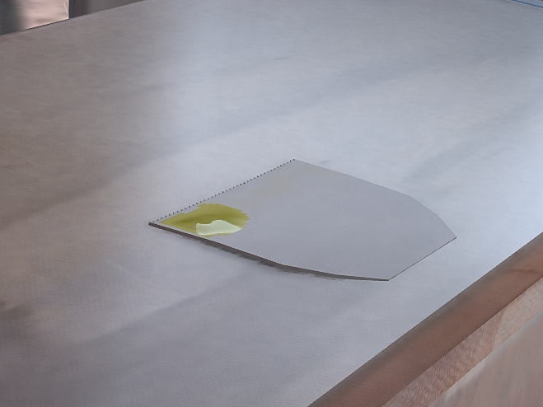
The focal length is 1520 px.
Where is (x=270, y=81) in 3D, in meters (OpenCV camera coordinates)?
(0.000, -0.071, 0.884)

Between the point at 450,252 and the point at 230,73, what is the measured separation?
258 millimetres

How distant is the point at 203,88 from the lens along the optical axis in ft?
2.803

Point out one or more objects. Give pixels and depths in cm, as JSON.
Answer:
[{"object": "thin grey sheet", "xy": [298, 198], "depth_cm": 70.5}]

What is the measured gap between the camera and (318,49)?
962mm

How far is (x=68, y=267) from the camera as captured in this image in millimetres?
607

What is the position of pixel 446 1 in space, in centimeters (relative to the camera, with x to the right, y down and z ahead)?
(13.0, -15.0, 113.1)

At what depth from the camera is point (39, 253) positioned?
616 millimetres

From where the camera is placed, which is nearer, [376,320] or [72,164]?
[376,320]

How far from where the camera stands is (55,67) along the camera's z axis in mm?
856

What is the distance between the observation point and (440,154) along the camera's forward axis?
2.616ft

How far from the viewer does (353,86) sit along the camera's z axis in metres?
0.896

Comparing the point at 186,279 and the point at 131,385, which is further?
the point at 186,279

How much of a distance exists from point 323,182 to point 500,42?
349mm

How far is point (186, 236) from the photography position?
0.651m

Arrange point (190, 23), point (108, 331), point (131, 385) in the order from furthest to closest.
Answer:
point (190, 23)
point (108, 331)
point (131, 385)

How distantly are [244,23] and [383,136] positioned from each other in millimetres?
218

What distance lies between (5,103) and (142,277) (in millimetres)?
215
